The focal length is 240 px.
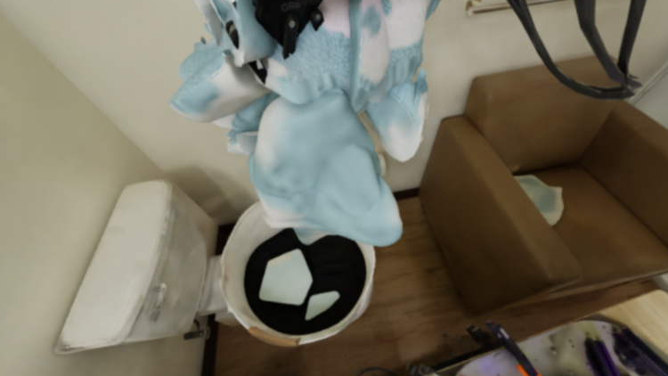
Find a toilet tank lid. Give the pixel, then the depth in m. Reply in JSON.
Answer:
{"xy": [110, 277], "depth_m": 0.657}

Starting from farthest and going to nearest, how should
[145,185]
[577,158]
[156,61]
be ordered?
[577,158] → [145,185] → [156,61]

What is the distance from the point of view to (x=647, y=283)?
4.035ft

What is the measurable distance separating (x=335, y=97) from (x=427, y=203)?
1.310 metres

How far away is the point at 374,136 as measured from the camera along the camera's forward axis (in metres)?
1.154

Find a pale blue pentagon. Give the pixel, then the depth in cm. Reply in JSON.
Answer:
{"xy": [280, 282], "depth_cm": 74.7}

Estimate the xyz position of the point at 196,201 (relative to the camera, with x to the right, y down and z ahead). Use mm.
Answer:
(-738, 75, 1313)

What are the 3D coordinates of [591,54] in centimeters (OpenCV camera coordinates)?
(105.1, -54.2, 99.5)

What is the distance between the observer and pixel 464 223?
1050mm

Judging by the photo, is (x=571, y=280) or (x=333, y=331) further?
(x=571, y=280)

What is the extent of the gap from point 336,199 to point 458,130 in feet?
2.874

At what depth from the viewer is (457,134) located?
3.296ft

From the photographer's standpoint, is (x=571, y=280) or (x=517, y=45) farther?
(x=517, y=45)

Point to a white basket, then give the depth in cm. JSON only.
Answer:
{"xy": [233, 263], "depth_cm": 72.9}

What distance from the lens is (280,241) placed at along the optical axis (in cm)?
87.3

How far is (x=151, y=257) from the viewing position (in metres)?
0.699

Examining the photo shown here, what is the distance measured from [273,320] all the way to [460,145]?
91.3 centimetres

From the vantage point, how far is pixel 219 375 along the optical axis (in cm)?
118.1

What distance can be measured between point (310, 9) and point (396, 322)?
4.469ft

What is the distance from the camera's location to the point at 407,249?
4.761 ft
